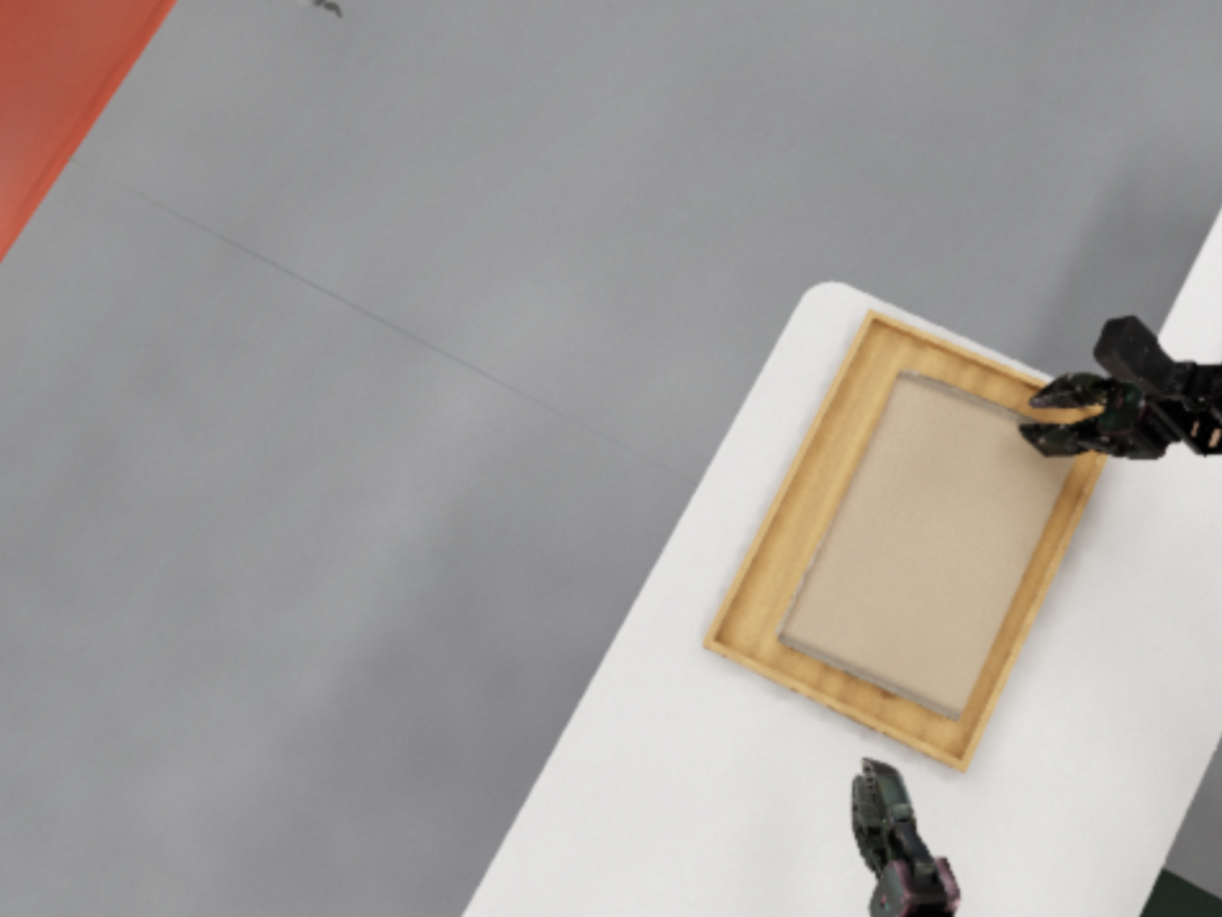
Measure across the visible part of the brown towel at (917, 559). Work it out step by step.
Actual size ≈ 33.5 cm
Opposite edges: (864, 680), (989, 401)
Size in pixels = √((989 − 864)² + (680 − 401)²) = 306 px
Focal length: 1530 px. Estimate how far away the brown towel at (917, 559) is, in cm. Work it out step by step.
Depth = focal length × actual size / size in pixels = 1530 × 33.5 / 306 = 167.5 cm
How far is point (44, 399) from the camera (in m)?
2.722
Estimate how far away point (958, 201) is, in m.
2.607
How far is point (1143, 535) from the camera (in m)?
1.627
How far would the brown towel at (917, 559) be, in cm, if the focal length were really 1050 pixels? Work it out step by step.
Depth = focal length × actual size / size in pixels = 1050 × 33.5 / 306 = 115.0 cm
